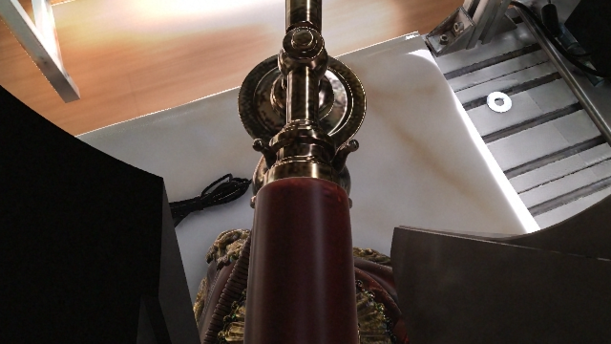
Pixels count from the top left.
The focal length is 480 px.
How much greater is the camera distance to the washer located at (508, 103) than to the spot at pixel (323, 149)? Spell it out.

three hundred nine millimetres

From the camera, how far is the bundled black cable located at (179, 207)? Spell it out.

four hundred ten millimetres

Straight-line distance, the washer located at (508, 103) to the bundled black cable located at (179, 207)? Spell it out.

three hundred twenty-nine millimetres

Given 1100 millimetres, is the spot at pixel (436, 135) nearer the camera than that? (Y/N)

Y

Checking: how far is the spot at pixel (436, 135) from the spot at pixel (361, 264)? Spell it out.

one hundred eighty-one millimetres

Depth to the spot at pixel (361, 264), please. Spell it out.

three hundred thirty-three millimetres

